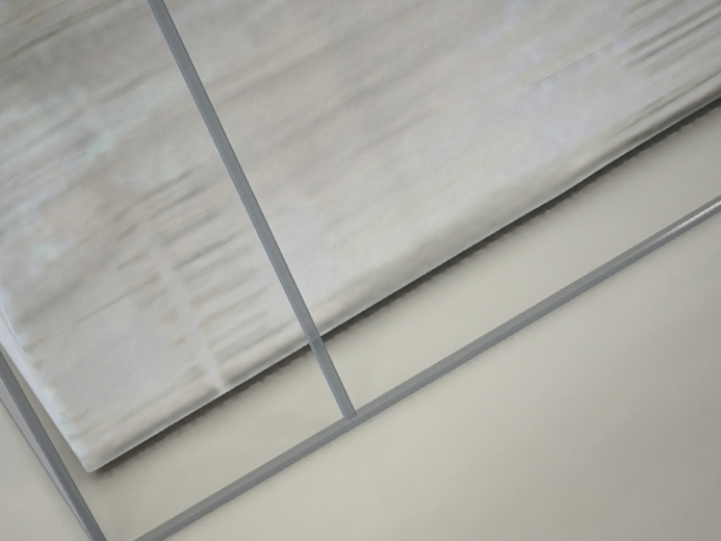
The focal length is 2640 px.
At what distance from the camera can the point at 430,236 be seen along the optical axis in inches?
20.50

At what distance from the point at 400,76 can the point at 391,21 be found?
0.039 feet

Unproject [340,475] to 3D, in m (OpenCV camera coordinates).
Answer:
(-0.004, 0.038, 0.490)

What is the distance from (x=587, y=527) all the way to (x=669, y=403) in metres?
0.03

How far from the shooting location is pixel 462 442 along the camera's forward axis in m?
0.49

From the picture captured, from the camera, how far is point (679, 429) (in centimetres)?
46.8

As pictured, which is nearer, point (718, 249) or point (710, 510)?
point (710, 510)

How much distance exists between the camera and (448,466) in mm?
482

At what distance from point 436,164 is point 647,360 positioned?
0.06m

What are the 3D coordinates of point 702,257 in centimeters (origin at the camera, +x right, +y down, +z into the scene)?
(6.5, -0.2, 50.4)

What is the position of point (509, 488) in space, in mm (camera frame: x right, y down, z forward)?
(27, 39, 471)

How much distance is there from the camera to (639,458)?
466mm

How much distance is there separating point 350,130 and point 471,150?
28 mm

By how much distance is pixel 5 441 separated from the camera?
53.4cm

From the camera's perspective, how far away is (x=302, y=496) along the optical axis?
0.49 m

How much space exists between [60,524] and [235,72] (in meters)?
0.09

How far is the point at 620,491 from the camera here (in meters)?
0.46

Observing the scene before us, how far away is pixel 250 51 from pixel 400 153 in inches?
1.60

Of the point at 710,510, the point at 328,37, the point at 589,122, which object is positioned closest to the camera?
the point at 710,510

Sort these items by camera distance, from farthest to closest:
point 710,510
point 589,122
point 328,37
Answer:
point 589,122
point 328,37
point 710,510

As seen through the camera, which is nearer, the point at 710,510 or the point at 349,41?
the point at 710,510

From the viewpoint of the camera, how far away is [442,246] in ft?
1.72

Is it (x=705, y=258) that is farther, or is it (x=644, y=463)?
(x=705, y=258)
